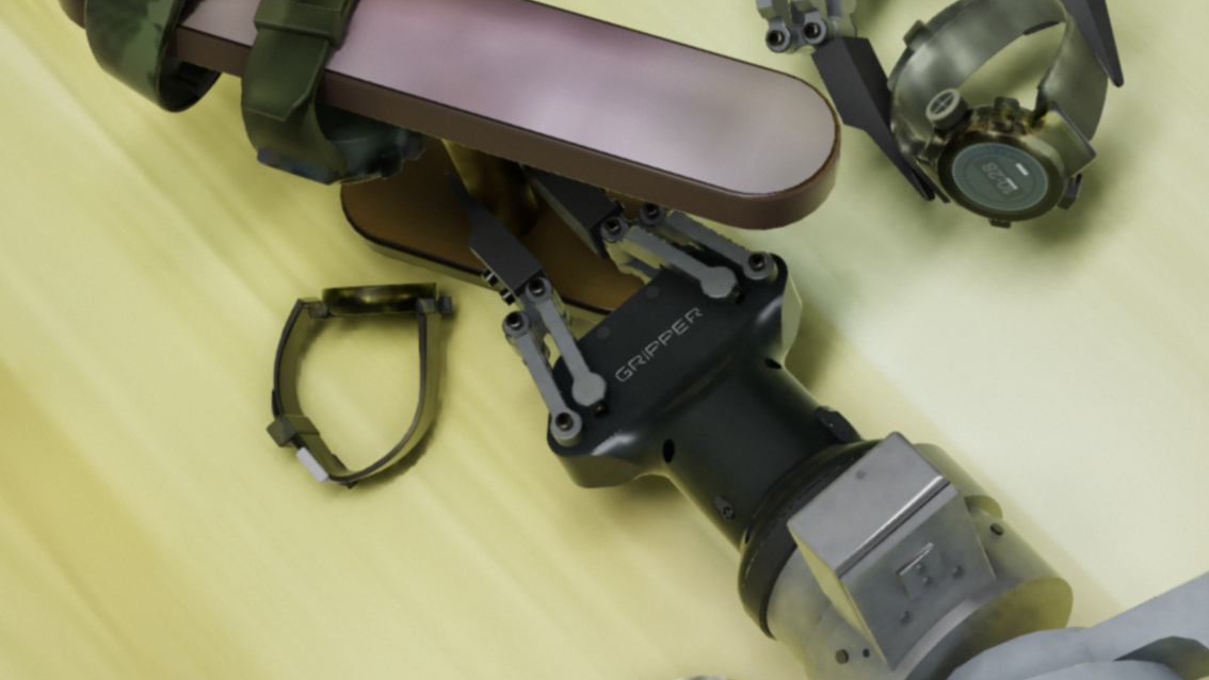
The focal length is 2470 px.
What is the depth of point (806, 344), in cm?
83.0
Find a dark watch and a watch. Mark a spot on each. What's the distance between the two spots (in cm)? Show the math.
Dark watch: at (322, 464), depth: about 82.0 cm
Watch: at (996, 161), depth: about 75.5 cm
Gap in the image plane: about 23.6 cm
Depth gap = 82.0 - 75.5 = 6.5 cm
Straight-line distance = sqrt(gap in the image plane^2 + depth gap^2) = sqrt(23.6^2 + 6.5^2) = 24.5 cm
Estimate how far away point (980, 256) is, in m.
0.834
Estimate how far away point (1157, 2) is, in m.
0.857
